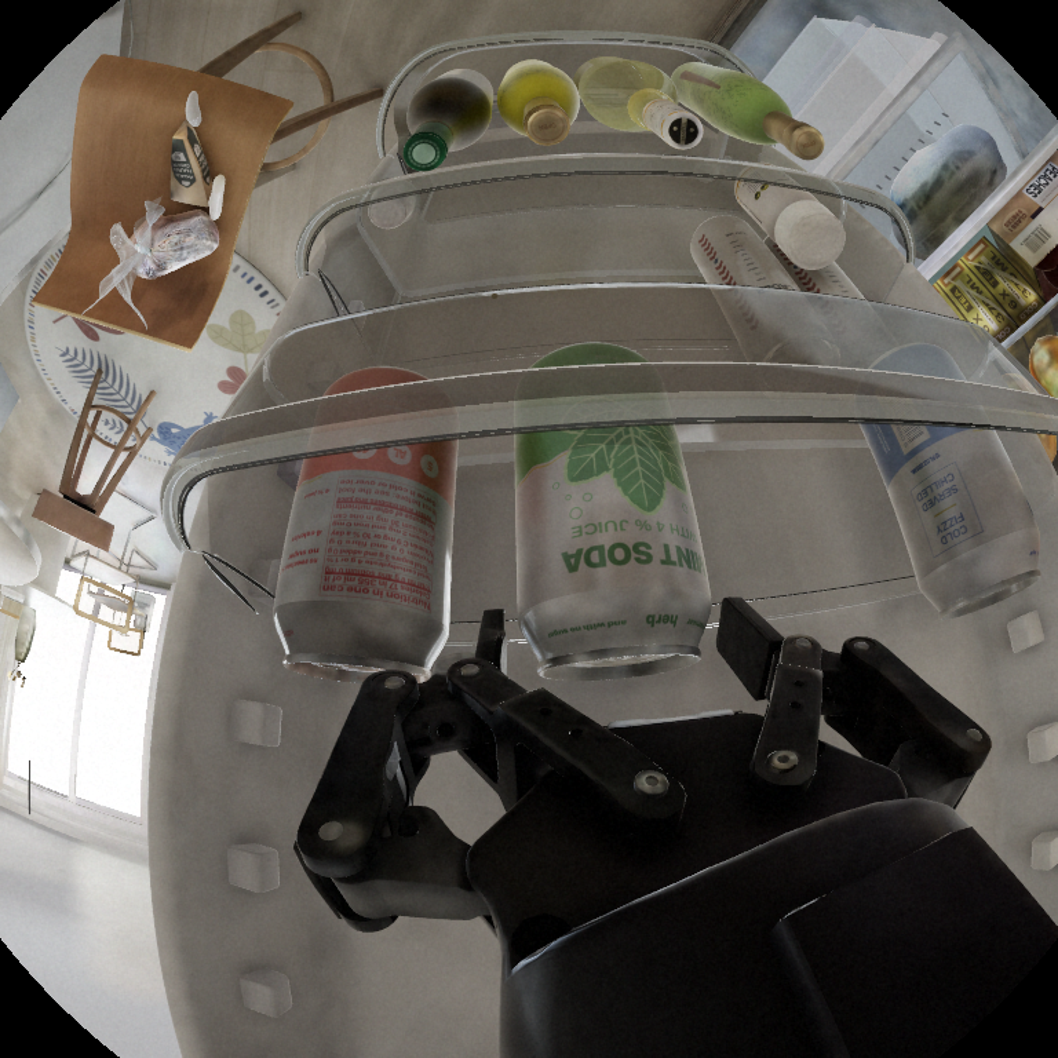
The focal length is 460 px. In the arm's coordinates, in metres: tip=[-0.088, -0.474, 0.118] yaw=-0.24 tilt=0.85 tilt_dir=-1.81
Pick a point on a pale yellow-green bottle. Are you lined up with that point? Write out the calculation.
Pale yellow-green bottle: at (652, 92)
Where the gripper would land, going straight down: (587, 418)
Gap right in the image: about 0.067 m
Gap up in the image: about 0.113 m
Image right, in the arm's axes = (cos(yaw), sin(yaw)) = (cos(-0.24), sin(-0.24)) = (0.971, -0.238)
Image up, in the arm's axes = (-sin(yaw), cos(yaw)) = (0.238, 0.971)
Move = gap right * image right + gap up * image up = 0.067 * (0.971, -0.238) + 0.113 * (0.238, 0.971) = (0.092, 0.094) m
New position = tip + move = (-0.088, -0.474) + (0.092, 0.094) = (0.004, -0.380) m
Distance to move = sqrt(0.092^2 + 0.094^2) = 0.132 m
Lined up (within 0.02 m)? 0.132 >= 0.02, so no
